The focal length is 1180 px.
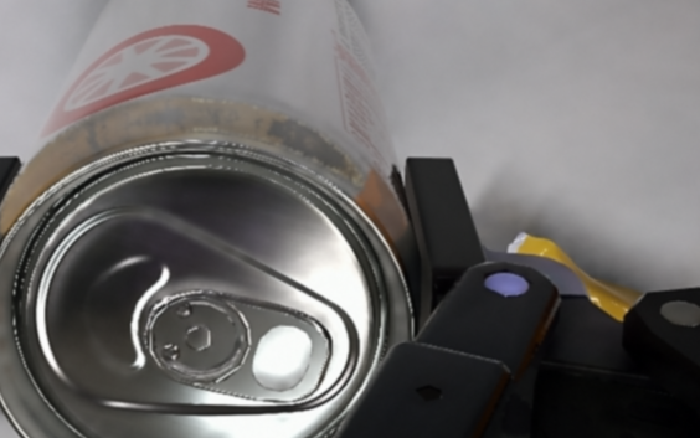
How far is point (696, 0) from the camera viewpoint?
0.244 m

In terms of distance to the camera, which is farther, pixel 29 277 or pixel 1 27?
pixel 1 27

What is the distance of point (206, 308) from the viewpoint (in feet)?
0.476

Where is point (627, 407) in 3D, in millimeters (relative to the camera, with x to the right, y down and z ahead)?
(30, 20, 130)

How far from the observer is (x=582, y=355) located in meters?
0.132

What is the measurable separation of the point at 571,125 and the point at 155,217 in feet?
0.441

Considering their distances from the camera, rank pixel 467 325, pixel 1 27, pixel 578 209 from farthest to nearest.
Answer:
1. pixel 578 209
2. pixel 1 27
3. pixel 467 325

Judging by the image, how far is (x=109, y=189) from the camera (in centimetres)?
14.0

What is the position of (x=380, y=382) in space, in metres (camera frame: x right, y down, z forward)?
(0.003, 0.015, 0.109)

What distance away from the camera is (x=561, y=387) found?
0.430 feet

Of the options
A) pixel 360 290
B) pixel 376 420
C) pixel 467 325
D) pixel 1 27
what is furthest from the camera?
pixel 1 27

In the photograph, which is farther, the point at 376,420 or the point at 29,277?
the point at 29,277

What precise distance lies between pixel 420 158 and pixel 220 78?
0.038m

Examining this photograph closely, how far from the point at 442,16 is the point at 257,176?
0.112 meters

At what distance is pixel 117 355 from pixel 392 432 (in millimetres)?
57

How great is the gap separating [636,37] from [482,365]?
0.497 ft

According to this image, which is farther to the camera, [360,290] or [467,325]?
[360,290]

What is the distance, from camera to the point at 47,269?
0.144 meters

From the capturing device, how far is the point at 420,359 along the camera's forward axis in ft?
0.369

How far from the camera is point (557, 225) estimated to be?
10.41 inches

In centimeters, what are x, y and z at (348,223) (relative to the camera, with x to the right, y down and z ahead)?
(0.0, 0.1, 14.5)

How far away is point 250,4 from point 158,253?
0.054 meters

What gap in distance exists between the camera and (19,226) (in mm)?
137
